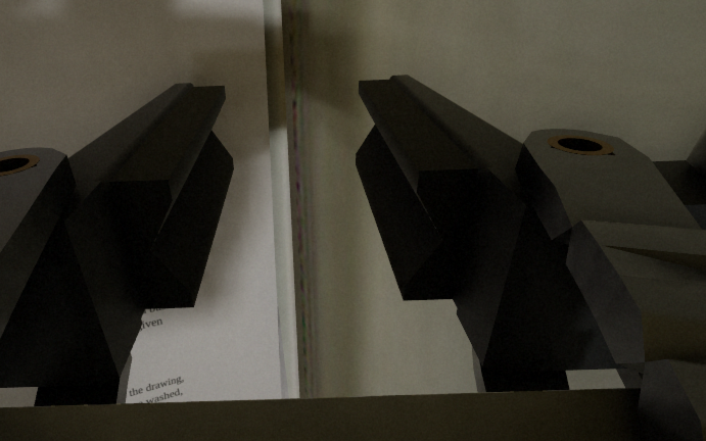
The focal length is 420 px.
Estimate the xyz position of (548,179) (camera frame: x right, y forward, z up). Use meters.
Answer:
(0.017, 0.040, 0.004)

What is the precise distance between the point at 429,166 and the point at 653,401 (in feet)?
0.12

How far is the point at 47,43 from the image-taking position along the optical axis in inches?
4.05

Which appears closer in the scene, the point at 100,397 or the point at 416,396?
the point at 416,396

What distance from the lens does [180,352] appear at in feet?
0.47

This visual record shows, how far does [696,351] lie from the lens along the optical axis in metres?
0.02

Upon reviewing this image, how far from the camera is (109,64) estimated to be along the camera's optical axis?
11.2 cm

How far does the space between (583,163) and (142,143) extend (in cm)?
5.8

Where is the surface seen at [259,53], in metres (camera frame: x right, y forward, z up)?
(-0.032, 0.136, 0.056)

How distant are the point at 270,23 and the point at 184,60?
0.04 meters

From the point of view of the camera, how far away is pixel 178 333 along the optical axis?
0.14 meters

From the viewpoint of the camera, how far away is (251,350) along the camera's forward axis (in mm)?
160

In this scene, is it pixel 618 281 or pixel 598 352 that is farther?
pixel 598 352

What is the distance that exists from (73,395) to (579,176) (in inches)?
2.43

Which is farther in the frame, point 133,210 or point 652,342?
point 133,210

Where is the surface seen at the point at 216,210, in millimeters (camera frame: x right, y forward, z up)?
(-28, 81, 2)

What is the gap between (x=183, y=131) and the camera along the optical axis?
0.07 m

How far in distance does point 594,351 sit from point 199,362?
13.2 centimetres

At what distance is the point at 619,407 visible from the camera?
0.084 feet

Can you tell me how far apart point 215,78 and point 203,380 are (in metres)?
0.11

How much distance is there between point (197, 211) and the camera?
74 millimetres
